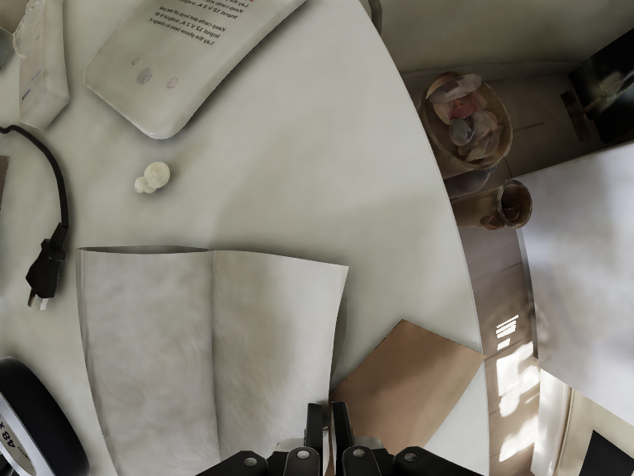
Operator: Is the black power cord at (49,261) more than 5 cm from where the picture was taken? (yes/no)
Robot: Yes.
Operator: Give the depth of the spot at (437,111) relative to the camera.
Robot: 47.3 cm.
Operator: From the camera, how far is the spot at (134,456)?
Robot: 8.9 cm.
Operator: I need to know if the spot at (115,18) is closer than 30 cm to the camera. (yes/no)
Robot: Yes.
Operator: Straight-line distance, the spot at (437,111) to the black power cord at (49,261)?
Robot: 59.1 cm.
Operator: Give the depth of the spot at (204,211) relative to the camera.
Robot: 14.2 cm.
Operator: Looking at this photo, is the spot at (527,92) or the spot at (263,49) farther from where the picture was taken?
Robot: The spot at (527,92).
